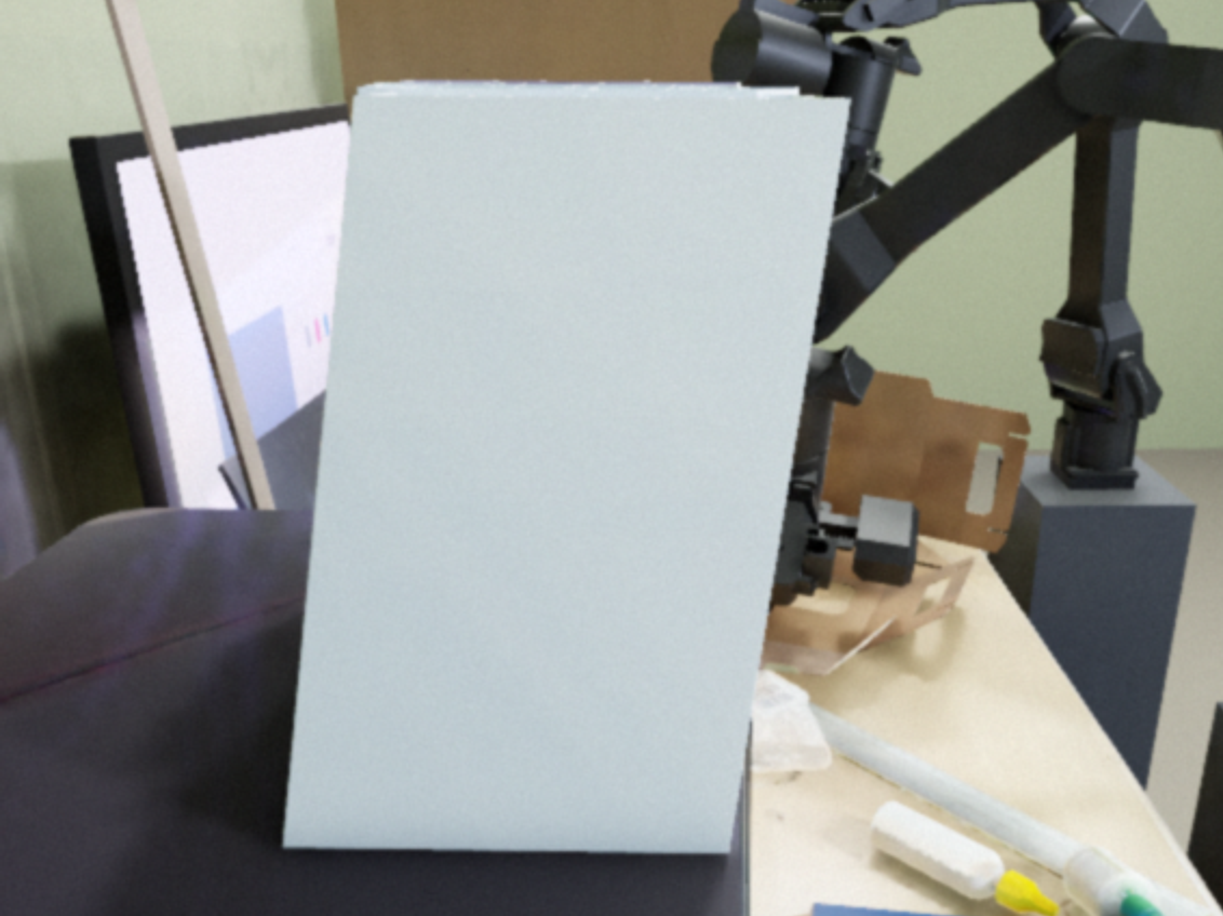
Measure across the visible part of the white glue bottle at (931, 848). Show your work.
Real size ≈ 6.6 cm
Endpoints: (872, 819), (998, 882)
Size in pixels = √((998 − 872)² + (882 − 819)²) = 141 px
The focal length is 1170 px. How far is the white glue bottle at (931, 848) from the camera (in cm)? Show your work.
Distance = focal length × real size / size in pixels = 1170 × 6.6 / 141 = 54.8 cm
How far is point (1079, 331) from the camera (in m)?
1.02
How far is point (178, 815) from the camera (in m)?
0.35
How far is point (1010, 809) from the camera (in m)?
0.62
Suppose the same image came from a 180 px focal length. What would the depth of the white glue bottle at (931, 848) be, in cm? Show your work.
Distance = focal length × real size / size in pixels = 180 × 6.6 / 141 = 8.4 cm
